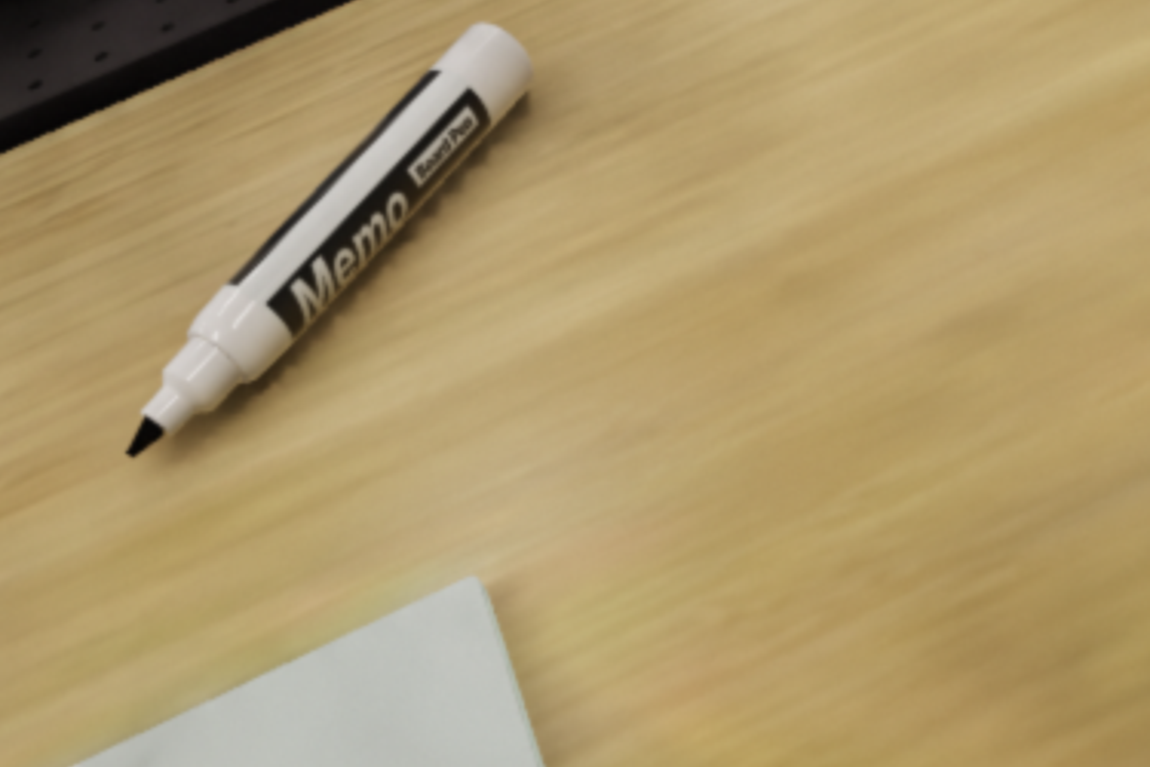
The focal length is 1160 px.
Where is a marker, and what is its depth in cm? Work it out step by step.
Pixel: (400, 145)
Edge pixels: (126, 452), (518, 41)
Size in pixels = √((518 - 126)² + (452 - 41)²) = 568 px
True size ≈ 11.4 cm
Depth = focal length × true size / size in pixels = 1160 × 11.4 / 568 = 23.3 cm
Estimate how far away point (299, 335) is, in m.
0.221
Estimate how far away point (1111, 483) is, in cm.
15.8
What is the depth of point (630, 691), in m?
0.157
